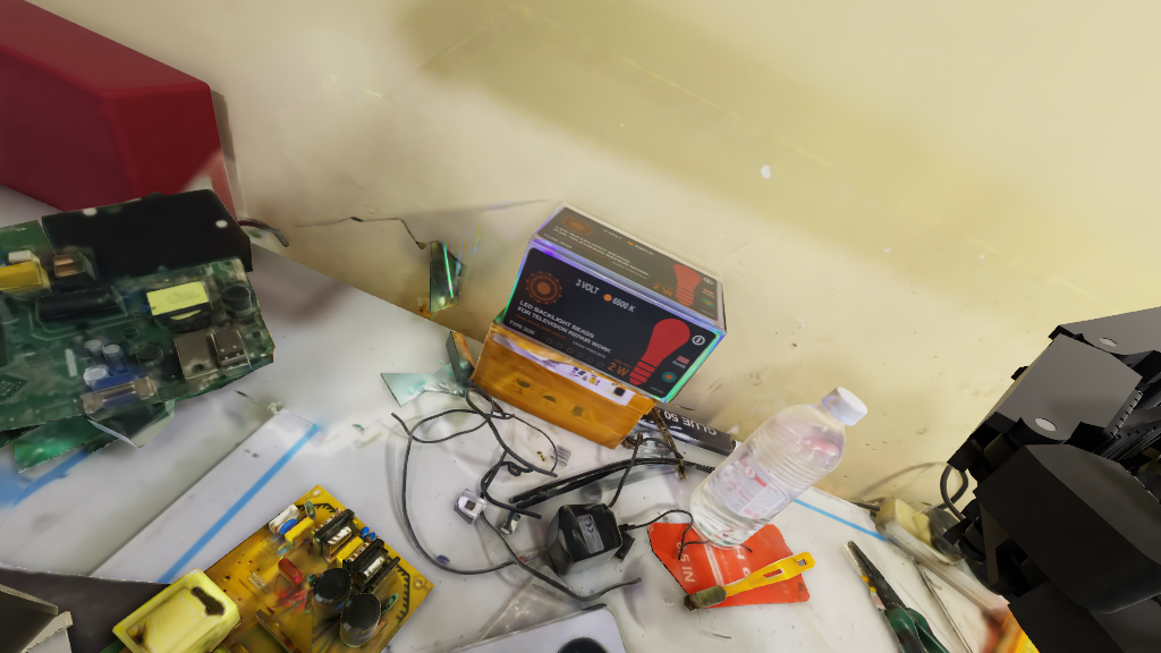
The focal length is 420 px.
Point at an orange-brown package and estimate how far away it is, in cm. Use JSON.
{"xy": [598, 381], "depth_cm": 40.6}
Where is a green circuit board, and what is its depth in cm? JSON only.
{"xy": [136, 314], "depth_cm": 27.3}
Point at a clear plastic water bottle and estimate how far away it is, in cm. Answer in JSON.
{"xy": [816, 441], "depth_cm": 34.5}
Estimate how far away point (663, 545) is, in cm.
39.8
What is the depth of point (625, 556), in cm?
37.2
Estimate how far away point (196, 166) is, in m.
0.444
